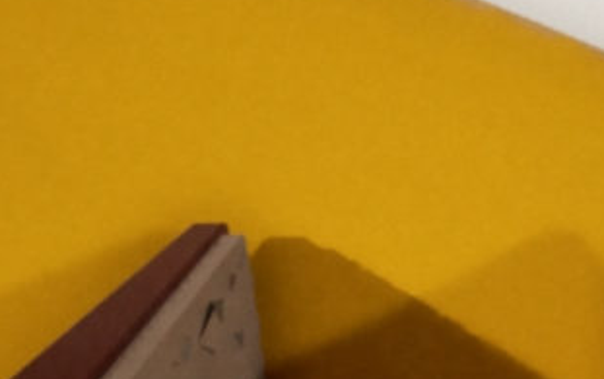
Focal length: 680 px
Could you tell me how far apart point (538, 43) and point (599, 278) really are? [mm] Answer in JSON. Answer: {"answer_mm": 36}
Please estimate how far point (509, 175) lies from point (53, 249). [mm] Answer in JSON. Answer: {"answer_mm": 52}
Camera-to-point (92, 59) range? [mm] Answer in JSON. Answer: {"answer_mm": 89}
How far back from the lens is point (354, 109)? [mm] Answer in JSON. Answer: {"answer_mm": 85}
How far is point (263, 253) from me, looking through this camera? [mm] Answer in JSON. Answer: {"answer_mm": 79}
